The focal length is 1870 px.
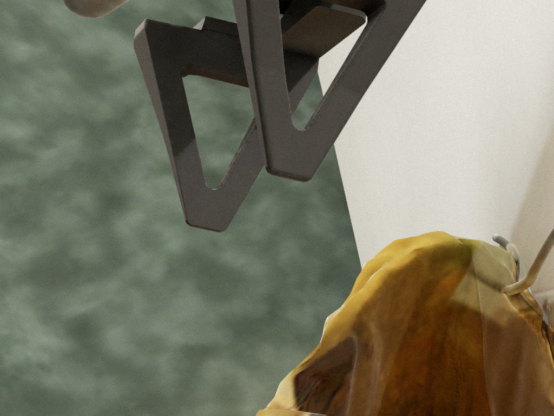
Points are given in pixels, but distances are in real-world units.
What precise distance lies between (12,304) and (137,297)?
16.9 centimetres

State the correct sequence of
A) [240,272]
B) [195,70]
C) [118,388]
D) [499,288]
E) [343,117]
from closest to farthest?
[343,117] → [195,70] → [499,288] → [118,388] → [240,272]

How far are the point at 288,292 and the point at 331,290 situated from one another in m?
0.061

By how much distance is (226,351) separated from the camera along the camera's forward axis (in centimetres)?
249.9

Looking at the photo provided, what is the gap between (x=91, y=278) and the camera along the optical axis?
258.2 cm

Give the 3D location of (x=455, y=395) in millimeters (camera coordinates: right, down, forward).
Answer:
(178, 187, 1862)

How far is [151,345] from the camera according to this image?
2.498 metres

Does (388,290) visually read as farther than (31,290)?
No

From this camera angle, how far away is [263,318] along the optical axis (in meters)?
2.548

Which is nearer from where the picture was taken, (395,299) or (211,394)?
(395,299)

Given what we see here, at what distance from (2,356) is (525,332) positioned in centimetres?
96.6

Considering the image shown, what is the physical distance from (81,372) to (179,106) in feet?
5.936

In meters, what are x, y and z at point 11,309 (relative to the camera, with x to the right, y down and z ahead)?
(-0.360, 0.136, 2.530)

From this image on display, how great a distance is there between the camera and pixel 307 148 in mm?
585

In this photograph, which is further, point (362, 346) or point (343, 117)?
point (362, 346)

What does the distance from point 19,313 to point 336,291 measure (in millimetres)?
436

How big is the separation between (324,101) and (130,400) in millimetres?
1871

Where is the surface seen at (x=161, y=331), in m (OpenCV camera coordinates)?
(-0.155, 0.166, 2.518)

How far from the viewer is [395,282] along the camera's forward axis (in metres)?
1.726

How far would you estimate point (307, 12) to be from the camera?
657mm

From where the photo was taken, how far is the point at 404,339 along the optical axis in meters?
1.800

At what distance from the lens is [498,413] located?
5.867ft

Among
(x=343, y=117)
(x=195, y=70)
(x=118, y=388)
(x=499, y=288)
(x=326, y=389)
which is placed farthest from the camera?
(x=118, y=388)
